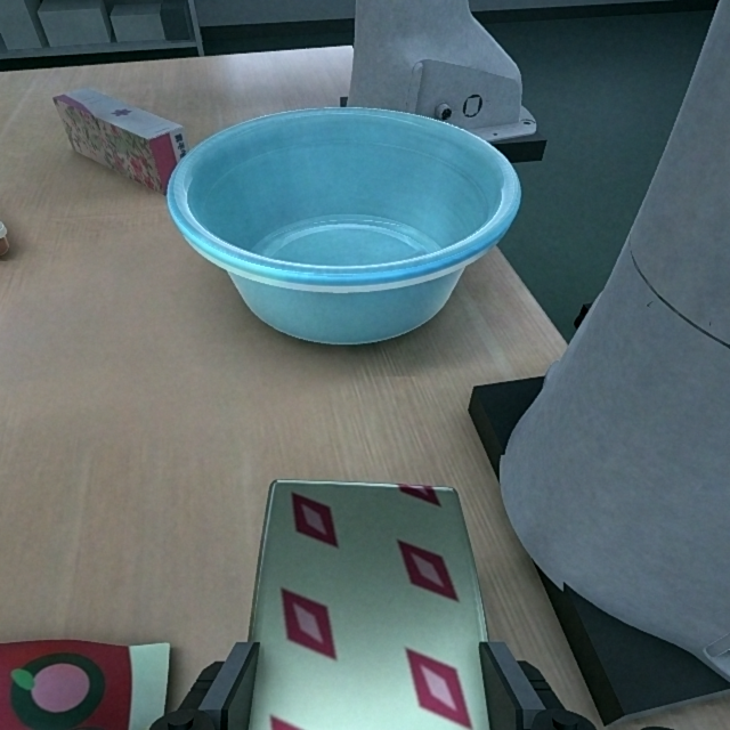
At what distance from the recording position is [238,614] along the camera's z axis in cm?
24.3

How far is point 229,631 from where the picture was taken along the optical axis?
0.779 feet

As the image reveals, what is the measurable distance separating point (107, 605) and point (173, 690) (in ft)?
0.176

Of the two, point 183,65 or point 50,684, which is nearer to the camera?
point 50,684

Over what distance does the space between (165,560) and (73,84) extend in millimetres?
774

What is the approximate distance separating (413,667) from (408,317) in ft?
0.791

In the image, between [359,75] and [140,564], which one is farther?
[359,75]

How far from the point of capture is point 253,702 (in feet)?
0.440

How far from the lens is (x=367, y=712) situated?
0.134m

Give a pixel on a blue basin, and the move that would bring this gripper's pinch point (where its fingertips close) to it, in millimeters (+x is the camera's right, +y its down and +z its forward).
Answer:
(347, 179), offset (-18, -257, 320)

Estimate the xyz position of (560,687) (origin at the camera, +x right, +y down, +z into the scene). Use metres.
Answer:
(0.085, 0.140, 0.223)

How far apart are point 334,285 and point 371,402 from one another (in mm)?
88

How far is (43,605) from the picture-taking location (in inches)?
9.64

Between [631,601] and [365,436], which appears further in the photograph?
[365,436]

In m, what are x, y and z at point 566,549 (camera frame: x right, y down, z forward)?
(0.088, 0.081, 0.224)

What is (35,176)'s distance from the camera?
1.801 ft

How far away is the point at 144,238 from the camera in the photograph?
0.466 metres

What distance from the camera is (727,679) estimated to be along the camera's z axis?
203 mm
